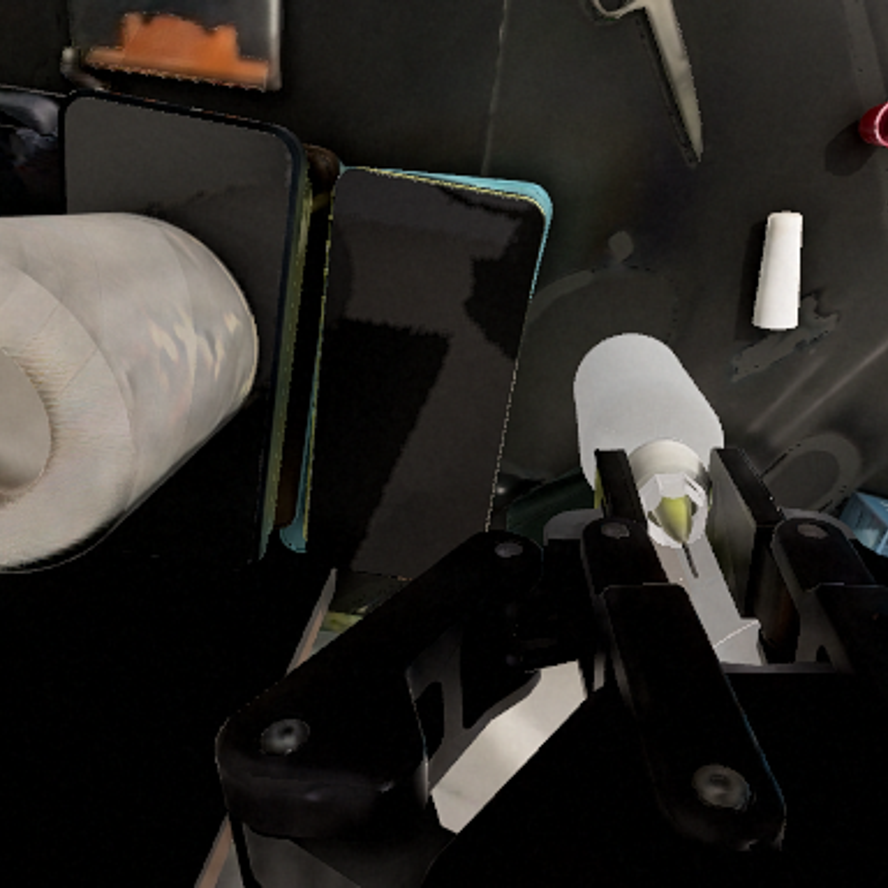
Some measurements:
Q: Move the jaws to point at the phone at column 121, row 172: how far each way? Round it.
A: Shift 17 cm to the left and 7 cm up.
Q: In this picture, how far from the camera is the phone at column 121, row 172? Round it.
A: Roughly 24 cm.
